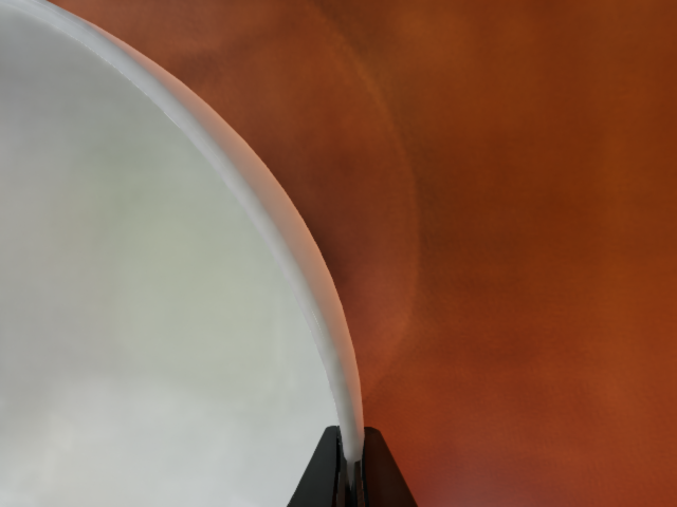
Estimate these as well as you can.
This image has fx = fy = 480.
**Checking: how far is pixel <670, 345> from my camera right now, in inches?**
About 5 in.

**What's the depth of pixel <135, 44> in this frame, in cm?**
About 15 cm.

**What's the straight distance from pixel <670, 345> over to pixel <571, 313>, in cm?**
About 2 cm.

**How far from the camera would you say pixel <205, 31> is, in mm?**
About 139 mm.

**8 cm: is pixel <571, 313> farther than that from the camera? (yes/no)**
Yes.

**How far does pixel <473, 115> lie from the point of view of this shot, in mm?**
About 117 mm.

